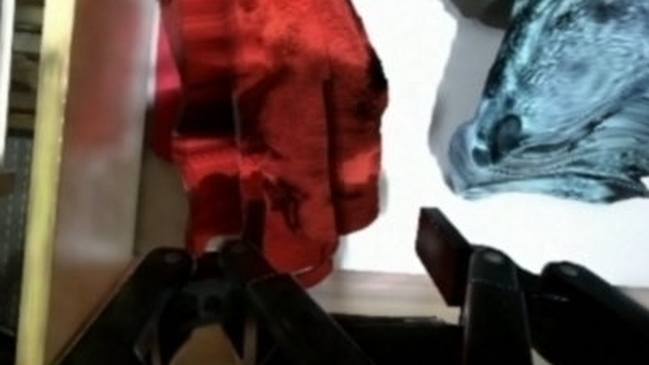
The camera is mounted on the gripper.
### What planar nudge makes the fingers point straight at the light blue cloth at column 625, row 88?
right: 6.8in, up: 1.8in

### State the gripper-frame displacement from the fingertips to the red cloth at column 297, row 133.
left: 0.6in, up: 0.8in, forward: 2.3in

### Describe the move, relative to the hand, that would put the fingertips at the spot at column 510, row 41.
right: 4.7in, up: 2.8in, forward: 3.9in

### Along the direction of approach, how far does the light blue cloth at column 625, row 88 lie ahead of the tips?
roughly 2.7in

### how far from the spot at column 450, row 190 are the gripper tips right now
roughly 8.4in

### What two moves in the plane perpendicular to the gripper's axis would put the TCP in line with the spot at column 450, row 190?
right: 4.9in, down: 2.4in

